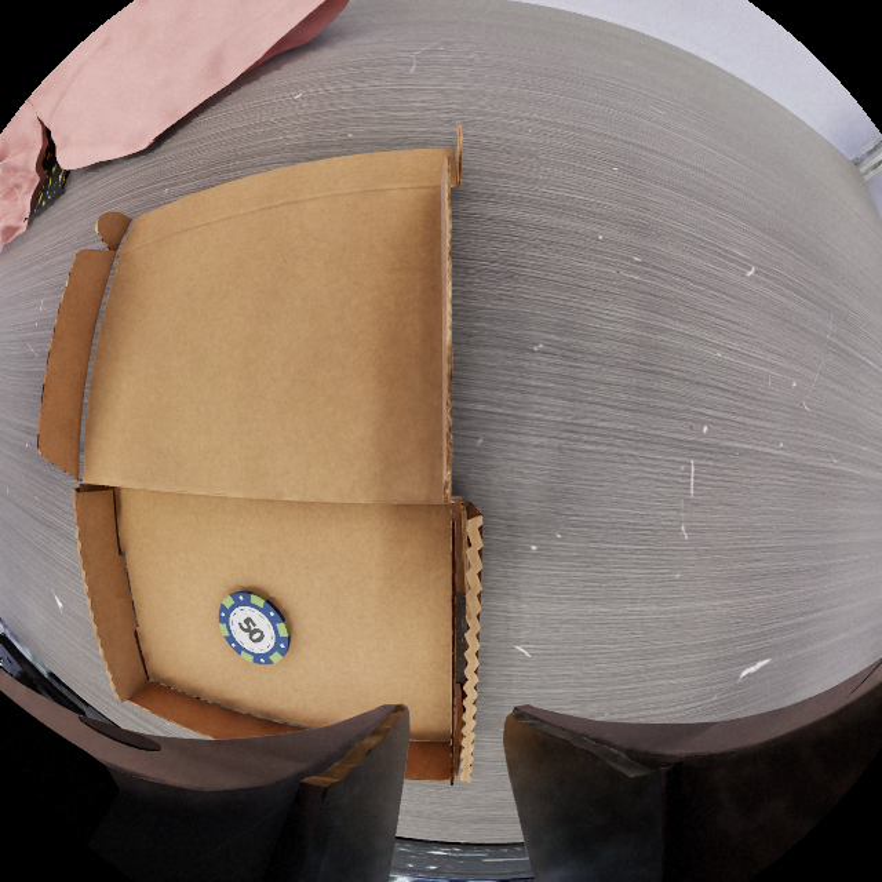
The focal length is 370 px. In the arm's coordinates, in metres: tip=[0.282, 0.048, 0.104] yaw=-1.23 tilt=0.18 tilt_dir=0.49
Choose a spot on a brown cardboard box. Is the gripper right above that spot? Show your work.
Brown cardboard box: at (341, 302)
Spot straight below the gripper: (454, 598)
Offset right in the image ≈ -0.042 m
Offset up in the image ≈ 0.115 m
Image right, in the arm's axes = (cos(yaw), sin(yaw)) = (cos(-1.23), sin(-1.23)) = (0.334, -0.942)
Image up, in the arm's axes = (-sin(yaw), cos(yaw)) = (0.942, 0.334)
Move = offset right × image right + offset up × image up = -0.042 × (0.334, -0.942) + 0.115 × (0.942, 0.334) = (0.094, 0.078) m
Target = tip + move = (0.282, 0.048) + (0.094, 0.078) = (0.376, 0.126) m
Length of the move = √(0.094² + 0.078²) = 0.122 m
Lined up (within 0.02 m)? 0.122 ≥ 0.02, so no
